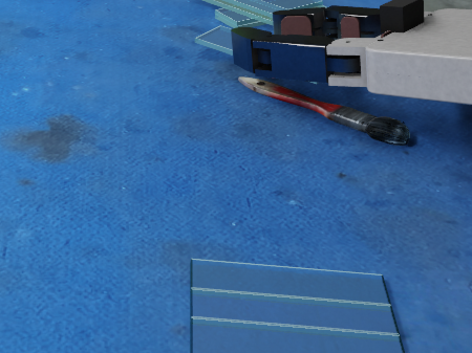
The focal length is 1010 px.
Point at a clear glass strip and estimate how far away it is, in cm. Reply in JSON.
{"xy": [293, 312], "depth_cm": 68.8}
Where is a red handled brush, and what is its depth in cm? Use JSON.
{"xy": [385, 134], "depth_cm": 92.2}
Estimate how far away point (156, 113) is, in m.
0.953
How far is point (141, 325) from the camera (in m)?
0.674
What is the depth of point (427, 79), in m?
0.819
